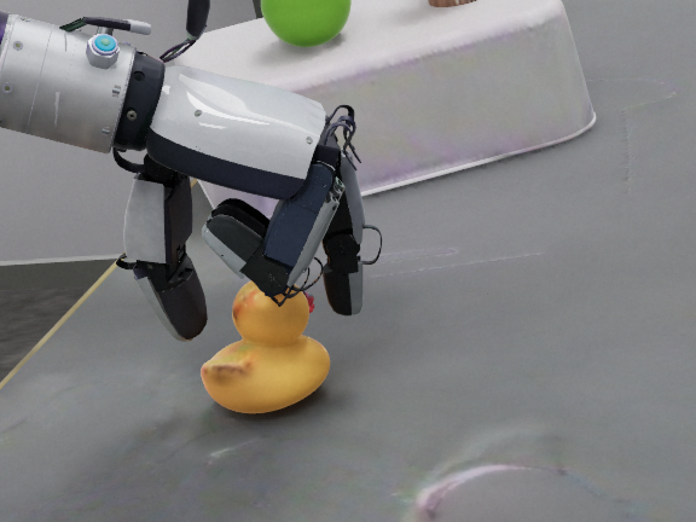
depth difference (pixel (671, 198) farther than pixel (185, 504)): 0.25 metres
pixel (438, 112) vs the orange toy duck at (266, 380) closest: the orange toy duck at (266, 380)
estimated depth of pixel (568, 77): 1.47 metres
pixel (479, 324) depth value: 1.22 metres
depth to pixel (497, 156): 1.47 metres
